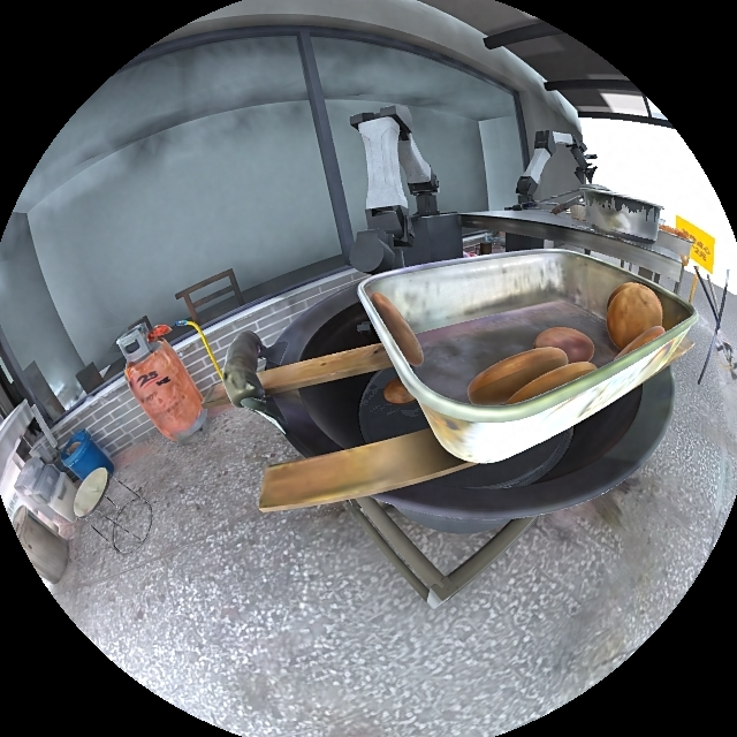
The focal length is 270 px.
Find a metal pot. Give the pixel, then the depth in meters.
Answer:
(627,211), 0.266 meters

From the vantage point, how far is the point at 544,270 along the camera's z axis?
0.32 m

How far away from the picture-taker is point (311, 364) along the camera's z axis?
310 millimetres

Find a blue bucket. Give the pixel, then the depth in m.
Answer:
(89,458), 0.905 m

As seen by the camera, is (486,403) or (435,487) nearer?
(486,403)

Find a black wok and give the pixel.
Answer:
[623, 441]

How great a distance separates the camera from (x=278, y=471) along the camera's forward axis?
0.19m

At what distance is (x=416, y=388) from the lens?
12.1 centimetres

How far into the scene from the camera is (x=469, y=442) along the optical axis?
0.433ft

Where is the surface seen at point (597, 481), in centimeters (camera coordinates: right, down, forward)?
(16.5, 8.2, 13.2)

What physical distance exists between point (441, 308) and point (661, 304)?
29.1 cm

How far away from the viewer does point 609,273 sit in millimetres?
240

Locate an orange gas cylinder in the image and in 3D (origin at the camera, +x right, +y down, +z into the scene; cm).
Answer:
(154, 358), at (-99.3, -4.5, 97.2)

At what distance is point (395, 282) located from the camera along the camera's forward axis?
30.5 cm

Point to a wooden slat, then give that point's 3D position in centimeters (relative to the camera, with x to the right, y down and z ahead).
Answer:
(408, 463), at (2.7, 6.5, 17.5)

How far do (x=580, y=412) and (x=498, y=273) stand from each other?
241 millimetres

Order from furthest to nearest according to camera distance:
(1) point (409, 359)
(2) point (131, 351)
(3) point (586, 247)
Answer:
1. (2) point (131, 351)
2. (3) point (586, 247)
3. (1) point (409, 359)

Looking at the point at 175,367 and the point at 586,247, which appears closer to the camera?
the point at 586,247

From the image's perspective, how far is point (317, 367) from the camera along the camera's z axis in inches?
11.83

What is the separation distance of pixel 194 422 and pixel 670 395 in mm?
1618

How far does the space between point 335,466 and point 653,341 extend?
0.796ft

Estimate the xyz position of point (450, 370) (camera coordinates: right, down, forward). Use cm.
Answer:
(7.9, 0.2, 24.8)
